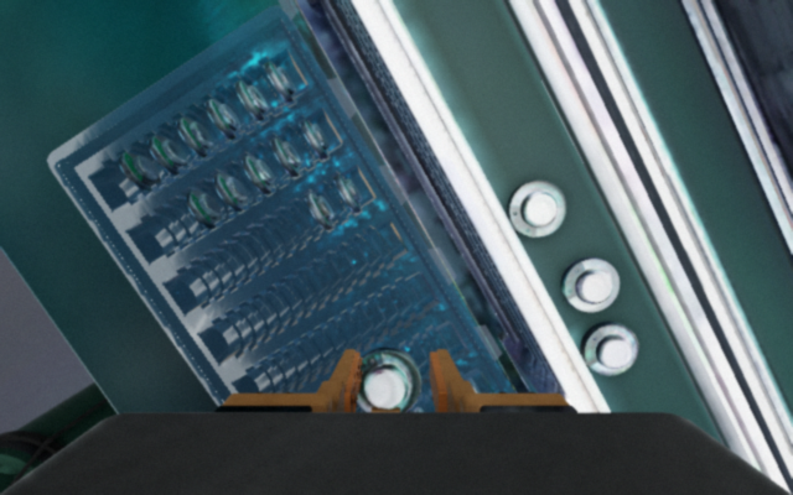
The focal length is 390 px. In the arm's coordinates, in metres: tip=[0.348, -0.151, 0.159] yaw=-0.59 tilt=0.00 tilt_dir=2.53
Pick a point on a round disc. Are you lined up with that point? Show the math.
Round disc: at (319, 137)
Where the gripper would land: (396, 283)
Gap right in the picture ~ -0.058 m
Gap up in the picture ~ 0.112 m
Picture right, in the arm's axes = (cos(yaw), sin(yaw)) = (cos(-0.59), sin(-0.59)) = (0.831, -0.556)
Picture up, in the arm's axes = (-sin(yaw), cos(yaw)) = (0.556, 0.831)
Move = gap right * picture right + gap up * picture up = -0.058 * (0.831, -0.556) + 0.112 * (0.556, 0.831) = (0.014, 0.125) m
Target = tip + move = (0.348, -0.151) + (0.014, 0.125) = (0.362, -0.026) m
Length of the move = sqrt(0.014**2 + 0.125**2) = 0.126 m
Lined up (within 0.02 m)? 0.126 >= 0.02, so no
